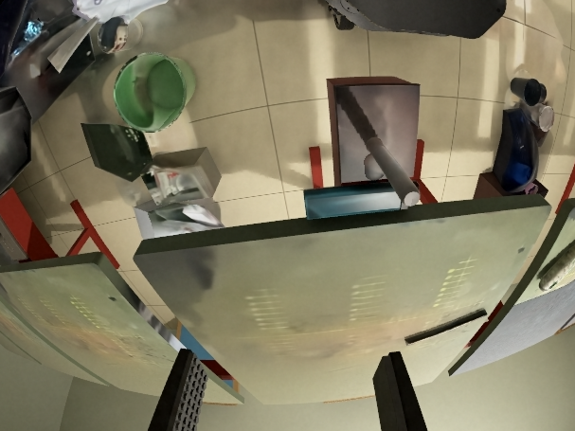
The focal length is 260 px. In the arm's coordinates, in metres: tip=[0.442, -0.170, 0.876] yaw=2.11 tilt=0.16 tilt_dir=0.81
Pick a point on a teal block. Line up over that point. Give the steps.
Teal block: at (348, 198)
Spot straight below the gripper: (289, 75)
Offset right in the image ≈ 0.041 m
Offset up in the image ≈ 0.009 m, ignoring height (the point only appears below the landing spot because of the viewpoint)
Image right, in the arm's axes = (cos(yaw), sin(yaw)) = (cos(2.11), sin(2.11)) = (-0.513, 0.858)
Image up, in the arm's axes = (-sin(yaw), cos(yaw)) = (-0.858, -0.513)
Move = offset right × image right + offset up × image up = 0.041 × (-0.513, 0.858) + 0.009 × (-0.858, -0.513) = (-0.029, 0.031) m
Goal = tip + move = (0.442, -0.170) + (-0.029, 0.031) = (0.413, -0.139) m
Distance to move = √((-0.029)² + 0.031²) = 0.042 m
Lined up to begin with (within 0.02 m)? 0.042 ≥ 0.02, so no
